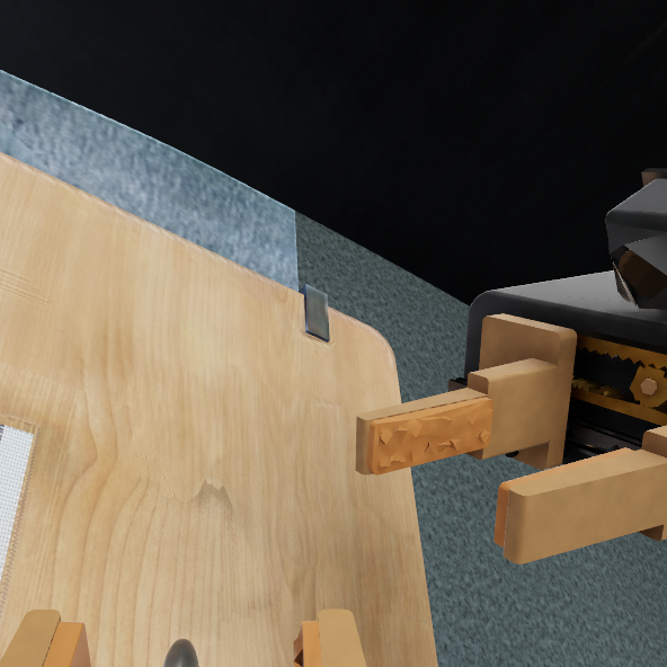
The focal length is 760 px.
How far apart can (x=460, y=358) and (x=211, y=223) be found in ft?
2.284

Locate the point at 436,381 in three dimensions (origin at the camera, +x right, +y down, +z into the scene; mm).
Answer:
(233, 113, 1761)

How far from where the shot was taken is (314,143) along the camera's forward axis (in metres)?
1.691

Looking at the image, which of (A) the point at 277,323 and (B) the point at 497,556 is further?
(B) the point at 497,556

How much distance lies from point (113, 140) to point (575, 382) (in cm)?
147.8

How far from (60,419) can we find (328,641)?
31.2 cm

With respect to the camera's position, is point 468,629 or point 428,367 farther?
point 428,367

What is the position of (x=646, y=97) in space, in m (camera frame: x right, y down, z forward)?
(0.641, -0.480, 1.699)

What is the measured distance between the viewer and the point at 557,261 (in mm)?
1990

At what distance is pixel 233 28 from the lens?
4.947 ft

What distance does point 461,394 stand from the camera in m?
0.186

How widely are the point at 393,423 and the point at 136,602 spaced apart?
0.728ft

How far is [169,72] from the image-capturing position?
1538 mm

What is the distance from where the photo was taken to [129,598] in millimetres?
334

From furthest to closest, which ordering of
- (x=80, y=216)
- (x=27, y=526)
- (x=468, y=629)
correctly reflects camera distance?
1. (x=468, y=629)
2. (x=80, y=216)
3. (x=27, y=526)

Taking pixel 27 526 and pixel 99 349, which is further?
pixel 99 349

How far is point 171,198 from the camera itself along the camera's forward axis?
1545 mm

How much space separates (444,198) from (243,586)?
1536 mm

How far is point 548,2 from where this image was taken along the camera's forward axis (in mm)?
1539

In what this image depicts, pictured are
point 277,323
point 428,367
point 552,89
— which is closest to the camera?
point 277,323

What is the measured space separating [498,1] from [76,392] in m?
1.399

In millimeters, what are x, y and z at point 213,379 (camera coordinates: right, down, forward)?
(-72, 28, 450)

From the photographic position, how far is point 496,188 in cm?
182.0
